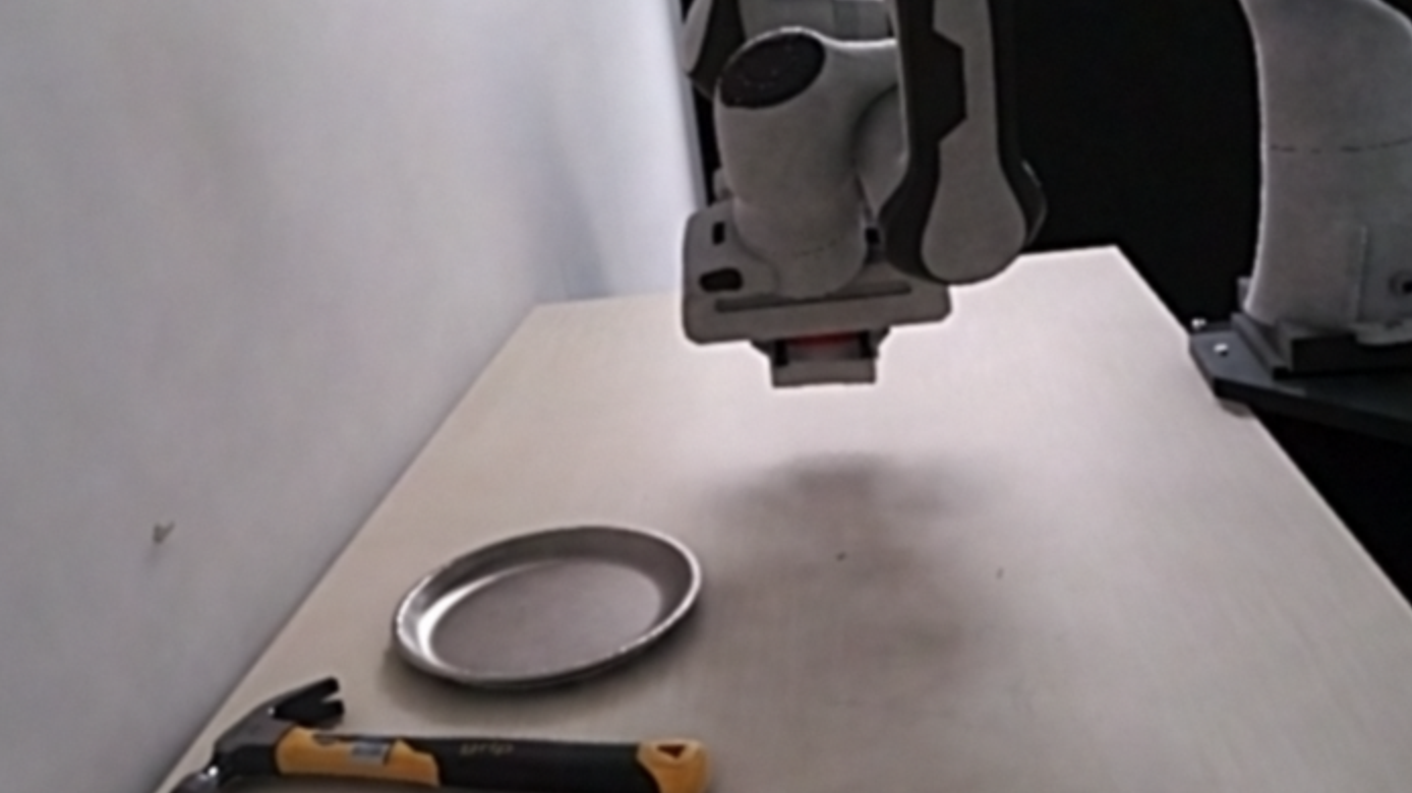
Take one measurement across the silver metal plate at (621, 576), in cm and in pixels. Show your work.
Real size ≈ 19.9 cm
Edge pixels: (393, 637), (699, 576)
Size in pixels = √((699 − 393)² + (637 − 576)²) = 312 px
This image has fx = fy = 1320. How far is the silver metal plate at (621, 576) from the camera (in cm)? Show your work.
Distance = focal length × real size ÷ size in pixels = 1320 × 19.9 ÷ 312 = 84.2 cm
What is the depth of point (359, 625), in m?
0.90
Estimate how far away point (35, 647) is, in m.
0.65
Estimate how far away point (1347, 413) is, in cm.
96.2
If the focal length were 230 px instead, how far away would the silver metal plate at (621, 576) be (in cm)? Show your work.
Distance = focal length × real size ÷ size in pixels = 230 × 19.9 ÷ 312 = 14.7 cm
